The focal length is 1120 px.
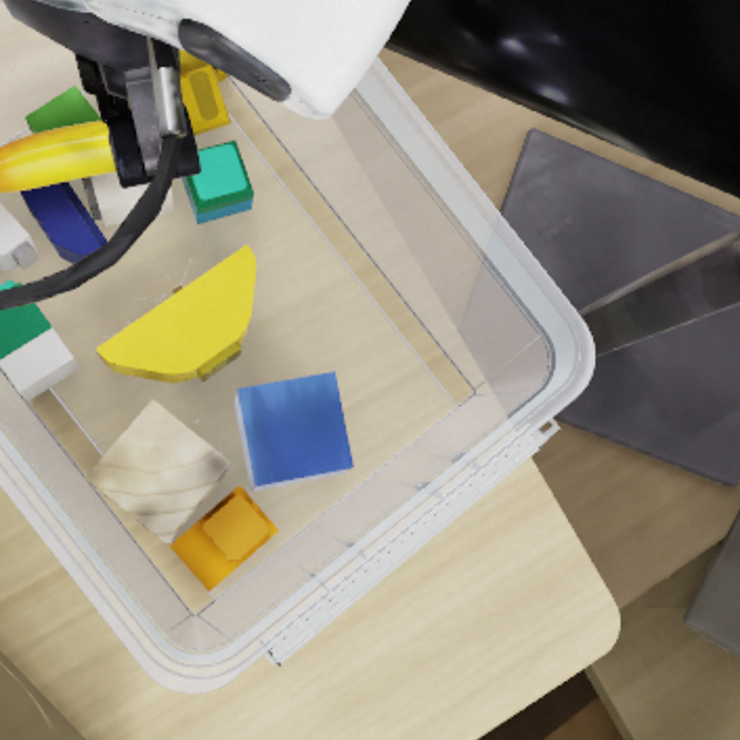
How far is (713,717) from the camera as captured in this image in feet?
2.647

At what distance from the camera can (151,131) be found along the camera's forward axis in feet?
1.200

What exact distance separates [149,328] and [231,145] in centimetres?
10.9

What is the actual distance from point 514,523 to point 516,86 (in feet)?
0.799

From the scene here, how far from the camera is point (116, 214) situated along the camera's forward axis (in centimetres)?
61.0

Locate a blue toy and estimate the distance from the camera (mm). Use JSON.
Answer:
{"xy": [277, 443], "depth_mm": 569}

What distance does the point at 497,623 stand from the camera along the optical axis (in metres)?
0.626

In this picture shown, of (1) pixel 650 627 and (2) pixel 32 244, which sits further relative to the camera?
(1) pixel 650 627

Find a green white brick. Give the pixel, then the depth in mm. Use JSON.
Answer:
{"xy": [22, 340], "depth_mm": 577}

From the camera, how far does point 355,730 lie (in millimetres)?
605

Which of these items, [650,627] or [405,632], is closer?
[405,632]

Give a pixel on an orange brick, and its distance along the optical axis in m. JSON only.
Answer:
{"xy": [216, 560], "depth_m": 0.586}

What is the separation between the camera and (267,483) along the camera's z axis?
56.5 cm

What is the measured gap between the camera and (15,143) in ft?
1.873

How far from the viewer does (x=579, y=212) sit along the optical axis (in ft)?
2.739

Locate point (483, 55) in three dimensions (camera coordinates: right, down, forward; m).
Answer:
(0.059, -0.163, 0.578)

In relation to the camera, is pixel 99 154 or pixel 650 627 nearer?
pixel 99 154

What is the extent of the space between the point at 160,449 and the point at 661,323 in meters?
0.302

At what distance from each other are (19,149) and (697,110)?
0.341 metres

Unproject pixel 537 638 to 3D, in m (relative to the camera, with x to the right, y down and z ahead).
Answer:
(0.095, 0.152, 0.628)

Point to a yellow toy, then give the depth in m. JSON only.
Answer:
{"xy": [84, 154], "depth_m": 0.572}
